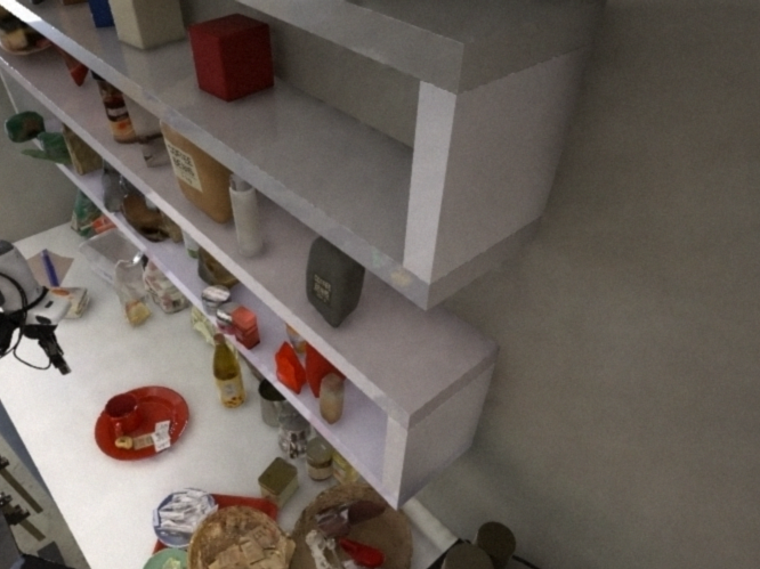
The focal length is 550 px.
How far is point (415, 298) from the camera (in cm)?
60.5
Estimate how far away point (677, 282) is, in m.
0.58
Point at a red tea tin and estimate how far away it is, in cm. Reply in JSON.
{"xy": [244, 316], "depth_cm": 110.3}
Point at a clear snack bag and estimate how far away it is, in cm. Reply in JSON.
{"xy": [137, 315], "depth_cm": 184.3}
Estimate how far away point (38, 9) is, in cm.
119.1
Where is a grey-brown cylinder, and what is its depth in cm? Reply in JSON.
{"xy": [470, 565], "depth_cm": 72.0}
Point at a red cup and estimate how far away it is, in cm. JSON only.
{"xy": [119, 405], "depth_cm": 158.2}
